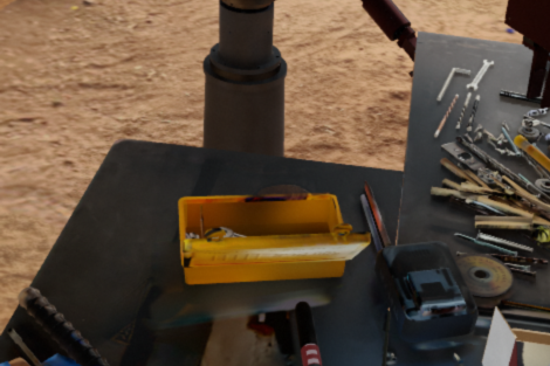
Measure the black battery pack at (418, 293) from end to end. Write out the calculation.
Physical size: about 8.4 cm
Endpoints: (388, 305), (463, 276)
Size in the image = sqrt((463 - 388)^2 + (305 - 276)^2) = 80 px
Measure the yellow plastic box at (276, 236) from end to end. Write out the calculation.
Physical size: about 17.3 cm
Endpoints: (180, 241), (368, 232)
Size in the image = sqrt((368 - 180)^2 + (241 - 232)^2) = 188 px
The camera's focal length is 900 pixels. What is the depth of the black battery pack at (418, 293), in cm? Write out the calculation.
Depth = focal length * physical size / size in the image = 900 * 8.4 / 80 = 94.5 cm
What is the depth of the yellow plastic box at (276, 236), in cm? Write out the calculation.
Depth = focal length * physical size / size in the image = 900 * 17.3 / 188 = 82.8 cm
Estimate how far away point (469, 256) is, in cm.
101.4
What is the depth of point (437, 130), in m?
1.236
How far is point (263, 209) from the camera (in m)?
1.020
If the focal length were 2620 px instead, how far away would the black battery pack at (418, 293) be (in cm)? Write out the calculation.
Depth = focal length * physical size / size in the image = 2620 * 8.4 / 80 = 275.1 cm
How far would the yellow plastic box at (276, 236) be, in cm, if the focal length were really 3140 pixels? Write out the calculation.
Depth = focal length * physical size / size in the image = 3140 * 17.3 / 188 = 288.9 cm
